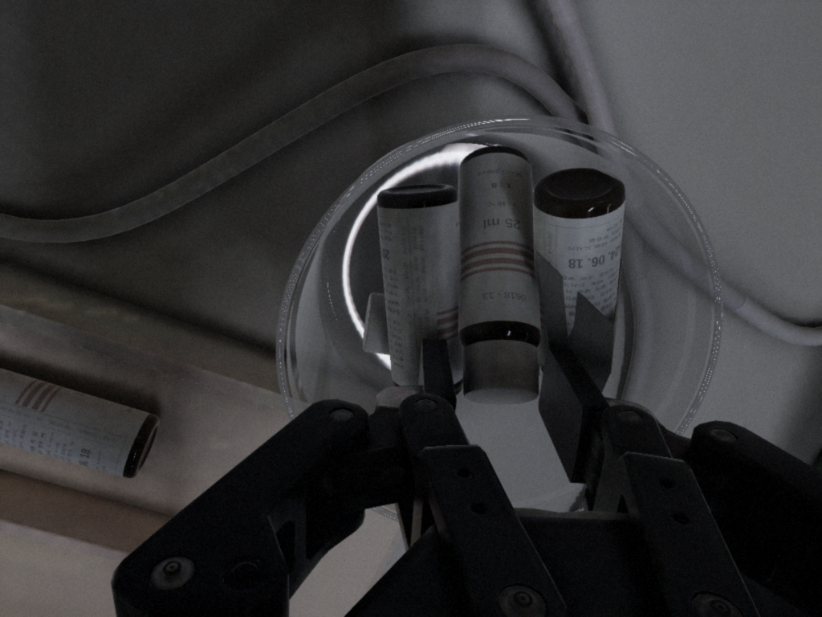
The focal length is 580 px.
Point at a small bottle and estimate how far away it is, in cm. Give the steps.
Position in the image: (26, 413)
Endpoints: (61, 459), (81, 392)
Span in pixels = √((81 - 61)² + (459 - 392)²) = 70 px
Real span ≈ 2.3 cm
Depth = focal length × real span / span in pixels = 580 × 2.3 / 70 = 19.1 cm
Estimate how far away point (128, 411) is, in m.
0.209
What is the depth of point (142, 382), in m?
0.218
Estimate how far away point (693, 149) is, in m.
0.205
